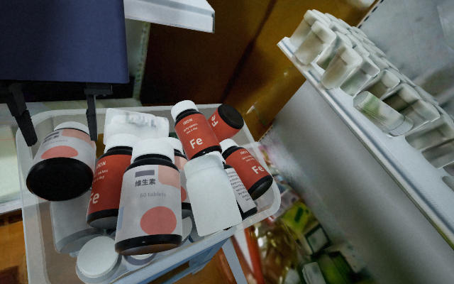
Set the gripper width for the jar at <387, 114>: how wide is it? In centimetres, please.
4.1 cm
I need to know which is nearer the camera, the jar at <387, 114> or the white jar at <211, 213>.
the white jar
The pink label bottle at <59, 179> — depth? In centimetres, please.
22.1 cm
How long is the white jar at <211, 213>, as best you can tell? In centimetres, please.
8.7 cm
